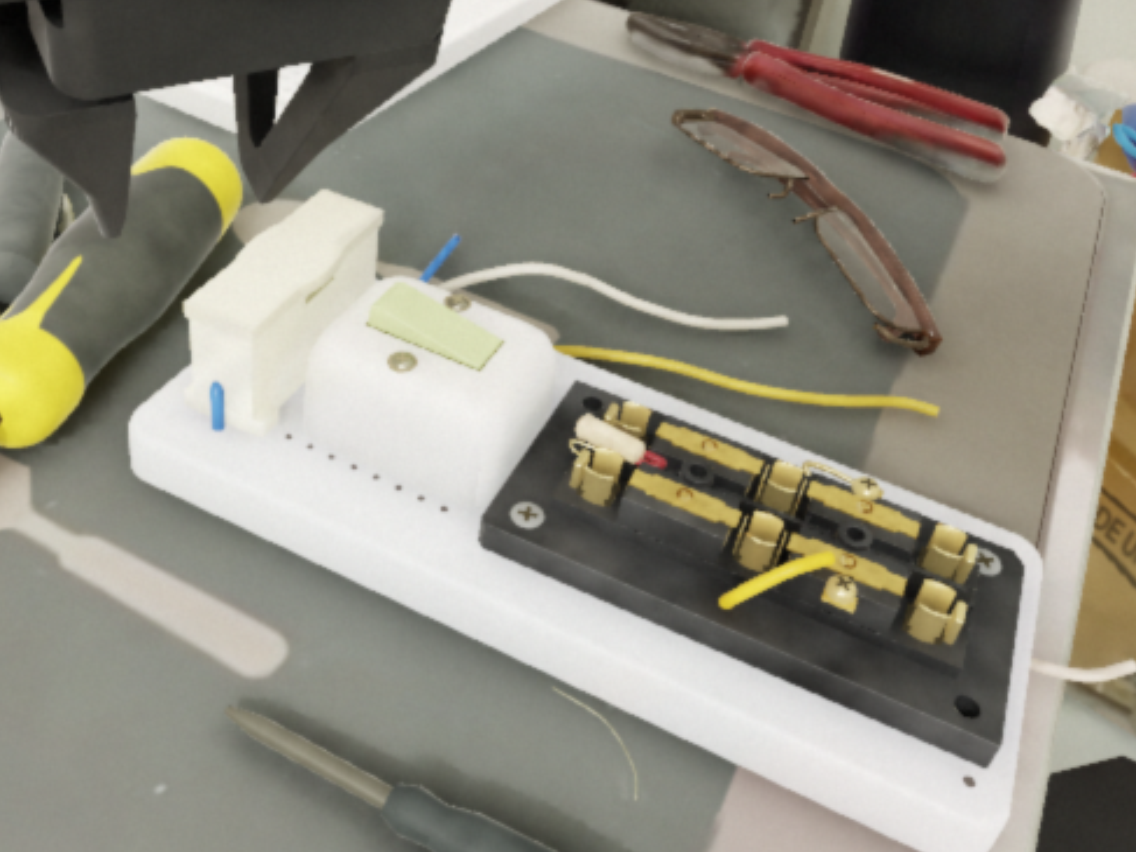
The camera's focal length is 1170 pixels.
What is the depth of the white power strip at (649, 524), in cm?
28.2
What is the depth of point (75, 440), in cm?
32.0
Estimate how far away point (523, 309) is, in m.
0.395
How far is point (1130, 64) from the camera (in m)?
1.080
